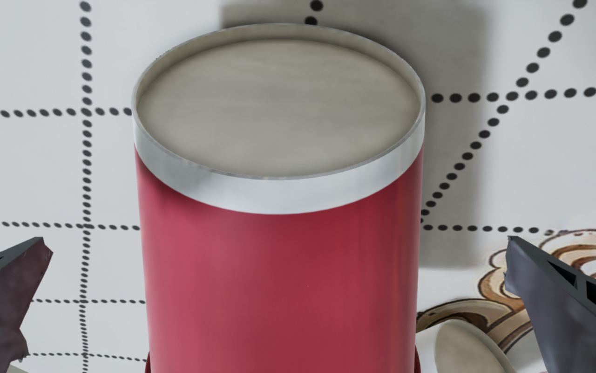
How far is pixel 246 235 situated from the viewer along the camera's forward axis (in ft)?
0.358

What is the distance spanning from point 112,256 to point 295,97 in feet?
0.483

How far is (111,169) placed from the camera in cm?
20.1

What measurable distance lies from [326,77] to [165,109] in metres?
0.038

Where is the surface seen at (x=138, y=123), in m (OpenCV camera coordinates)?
(-0.031, -0.012, 0.114)

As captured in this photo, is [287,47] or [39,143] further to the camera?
[39,143]

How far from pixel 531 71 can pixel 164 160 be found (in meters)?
0.098

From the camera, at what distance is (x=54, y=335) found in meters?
0.310

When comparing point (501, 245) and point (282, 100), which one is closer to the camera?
point (282, 100)

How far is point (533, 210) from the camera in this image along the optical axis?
187 mm

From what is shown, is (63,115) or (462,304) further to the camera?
(462,304)

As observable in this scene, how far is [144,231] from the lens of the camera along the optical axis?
0.131 meters

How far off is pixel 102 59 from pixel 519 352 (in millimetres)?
208

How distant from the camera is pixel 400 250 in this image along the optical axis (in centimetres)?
12.7

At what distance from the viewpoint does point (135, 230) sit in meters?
0.227

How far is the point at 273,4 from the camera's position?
5.74 inches

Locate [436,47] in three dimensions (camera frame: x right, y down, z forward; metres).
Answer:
(0.035, -0.035, 0.149)
